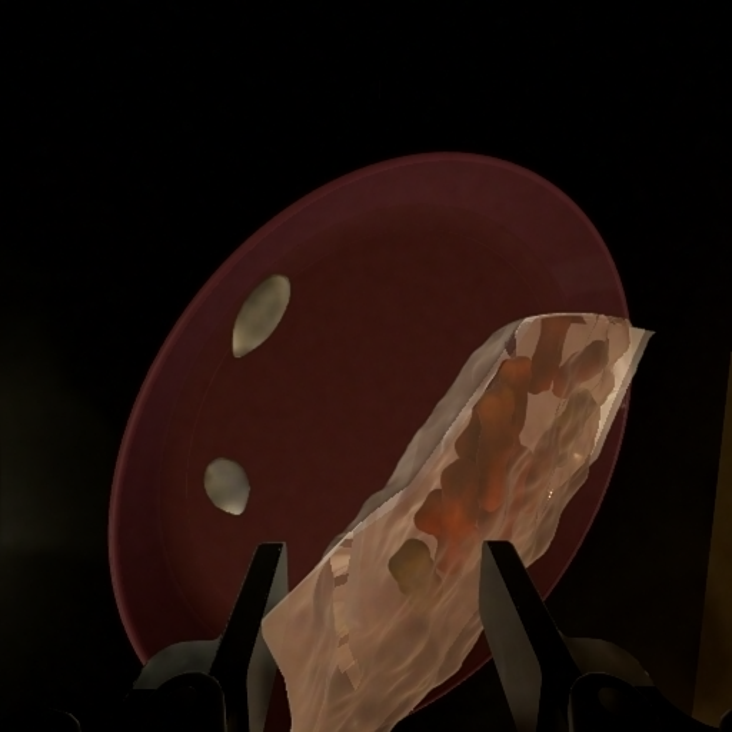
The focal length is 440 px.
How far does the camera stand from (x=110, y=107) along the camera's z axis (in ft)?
0.304

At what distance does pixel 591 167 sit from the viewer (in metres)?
0.168

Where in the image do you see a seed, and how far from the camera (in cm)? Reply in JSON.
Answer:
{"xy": [275, 289], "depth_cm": 11.3}

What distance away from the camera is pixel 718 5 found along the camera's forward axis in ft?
0.592

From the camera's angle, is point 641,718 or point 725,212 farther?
point 725,212

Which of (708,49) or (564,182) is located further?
(708,49)

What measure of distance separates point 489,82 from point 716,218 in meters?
0.161

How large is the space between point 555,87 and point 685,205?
0.102m

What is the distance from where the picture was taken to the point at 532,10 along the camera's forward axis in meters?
0.138

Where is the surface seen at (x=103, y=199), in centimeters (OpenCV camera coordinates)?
(-5.7, -3.6, 9.6)

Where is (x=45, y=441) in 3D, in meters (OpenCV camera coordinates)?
(-0.074, 0.017, 0.102)

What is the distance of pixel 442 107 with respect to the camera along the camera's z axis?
0.131 meters

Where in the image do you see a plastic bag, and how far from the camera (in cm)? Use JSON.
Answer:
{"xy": [452, 473], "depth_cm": 11.2}

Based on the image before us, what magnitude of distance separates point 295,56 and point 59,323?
0.273ft

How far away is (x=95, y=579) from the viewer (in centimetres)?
11.6

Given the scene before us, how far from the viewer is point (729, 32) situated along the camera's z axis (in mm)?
189

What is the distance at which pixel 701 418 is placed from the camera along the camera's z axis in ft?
0.888

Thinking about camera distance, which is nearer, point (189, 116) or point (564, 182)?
point (189, 116)

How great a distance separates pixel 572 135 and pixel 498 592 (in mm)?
153
